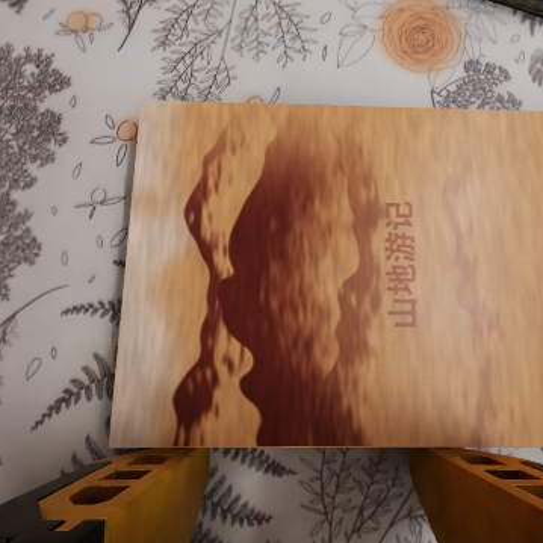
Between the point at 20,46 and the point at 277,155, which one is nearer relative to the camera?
the point at 277,155

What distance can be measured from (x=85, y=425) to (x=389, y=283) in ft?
0.424

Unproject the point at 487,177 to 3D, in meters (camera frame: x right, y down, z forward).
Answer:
(0.083, -0.037, 0.087)

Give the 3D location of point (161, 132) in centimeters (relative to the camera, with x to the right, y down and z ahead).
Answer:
(-4.1, -5.4, 9.4)

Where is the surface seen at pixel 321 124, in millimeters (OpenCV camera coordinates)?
(20, -58, 90)

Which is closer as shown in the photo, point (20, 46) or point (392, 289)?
point (392, 289)

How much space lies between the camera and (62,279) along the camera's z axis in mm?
115

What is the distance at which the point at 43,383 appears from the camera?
0.116 metres

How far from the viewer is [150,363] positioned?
0.094 meters

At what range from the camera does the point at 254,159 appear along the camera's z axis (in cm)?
9.2

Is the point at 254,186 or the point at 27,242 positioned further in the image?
the point at 27,242

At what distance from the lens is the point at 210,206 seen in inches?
3.66

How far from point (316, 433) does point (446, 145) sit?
11.4 centimetres

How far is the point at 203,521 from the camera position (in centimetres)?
11.3

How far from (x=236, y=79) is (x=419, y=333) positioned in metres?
0.133

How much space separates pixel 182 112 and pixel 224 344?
8.7 centimetres

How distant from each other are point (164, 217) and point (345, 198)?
0.218ft

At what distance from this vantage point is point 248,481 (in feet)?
0.368

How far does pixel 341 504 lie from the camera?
4.35 inches

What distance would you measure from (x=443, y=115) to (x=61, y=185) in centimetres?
16.3

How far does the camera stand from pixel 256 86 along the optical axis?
0.361ft
